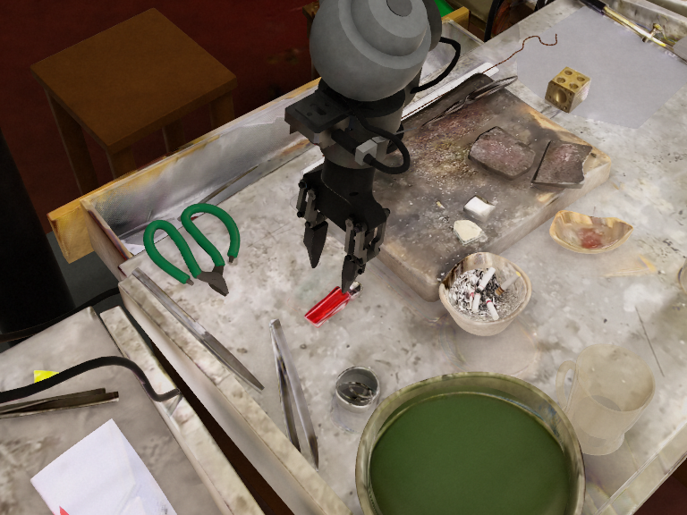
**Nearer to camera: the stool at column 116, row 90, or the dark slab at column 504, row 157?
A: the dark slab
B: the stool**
A

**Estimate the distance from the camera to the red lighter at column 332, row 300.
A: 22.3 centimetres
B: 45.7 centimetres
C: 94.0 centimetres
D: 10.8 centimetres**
C

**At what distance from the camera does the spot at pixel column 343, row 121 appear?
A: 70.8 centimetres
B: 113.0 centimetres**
A

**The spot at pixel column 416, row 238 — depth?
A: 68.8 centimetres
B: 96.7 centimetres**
B

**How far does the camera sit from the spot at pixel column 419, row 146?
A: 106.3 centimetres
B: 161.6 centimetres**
A

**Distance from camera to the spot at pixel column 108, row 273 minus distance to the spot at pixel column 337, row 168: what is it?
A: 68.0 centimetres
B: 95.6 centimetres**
B

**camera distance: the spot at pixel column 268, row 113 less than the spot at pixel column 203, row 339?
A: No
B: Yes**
A

